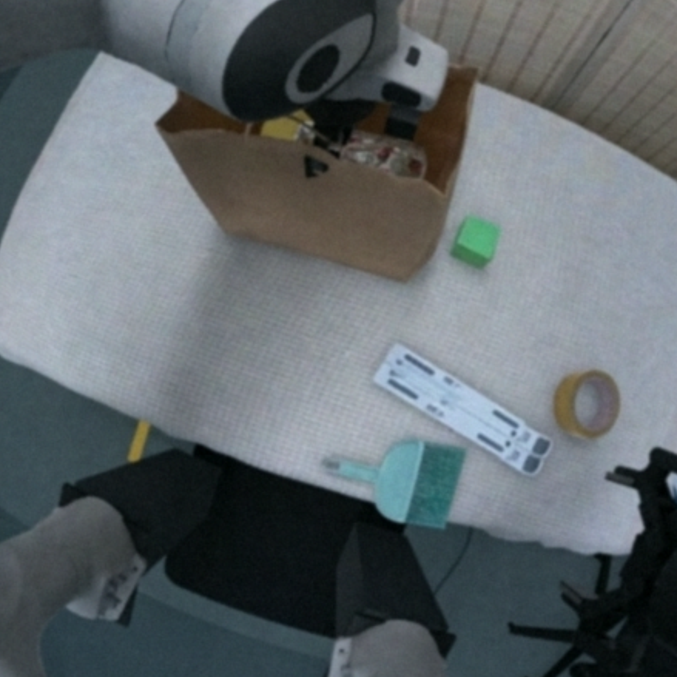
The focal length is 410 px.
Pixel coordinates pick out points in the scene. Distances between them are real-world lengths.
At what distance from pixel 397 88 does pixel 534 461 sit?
1.670ft

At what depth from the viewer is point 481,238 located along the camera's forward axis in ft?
1.76

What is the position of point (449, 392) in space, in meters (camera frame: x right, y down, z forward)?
(0.151, 0.074, 0.545)

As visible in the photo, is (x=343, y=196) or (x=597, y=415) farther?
(x=597, y=415)

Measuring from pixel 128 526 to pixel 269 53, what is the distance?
2.061 feet

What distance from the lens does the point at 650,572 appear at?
6.57 inches

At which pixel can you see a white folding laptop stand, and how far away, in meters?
(508, 427), 0.538 meters

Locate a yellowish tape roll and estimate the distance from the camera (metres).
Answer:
[568, 423], 0.519 metres

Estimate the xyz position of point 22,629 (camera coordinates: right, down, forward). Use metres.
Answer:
(-0.314, 0.282, 0.246)

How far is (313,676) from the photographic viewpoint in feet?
3.80

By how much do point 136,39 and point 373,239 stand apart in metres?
0.33

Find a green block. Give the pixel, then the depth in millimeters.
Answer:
(485, 235), 536 millimeters

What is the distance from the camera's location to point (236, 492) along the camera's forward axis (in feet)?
3.60

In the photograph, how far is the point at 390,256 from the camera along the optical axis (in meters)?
0.49

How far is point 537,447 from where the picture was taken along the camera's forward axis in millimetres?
532

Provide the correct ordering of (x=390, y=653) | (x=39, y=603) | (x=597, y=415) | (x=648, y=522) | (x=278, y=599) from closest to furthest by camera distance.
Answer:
(x=648, y=522)
(x=39, y=603)
(x=390, y=653)
(x=597, y=415)
(x=278, y=599)

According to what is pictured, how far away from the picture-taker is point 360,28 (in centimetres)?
18.0

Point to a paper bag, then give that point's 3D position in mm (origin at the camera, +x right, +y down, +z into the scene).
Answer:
(386, 238), at (52, -111, 444)

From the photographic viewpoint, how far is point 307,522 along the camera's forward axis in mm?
1085

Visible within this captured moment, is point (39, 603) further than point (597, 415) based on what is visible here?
No

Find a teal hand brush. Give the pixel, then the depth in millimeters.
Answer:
(397,486), 537 millimeters

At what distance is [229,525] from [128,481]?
1.695 ft
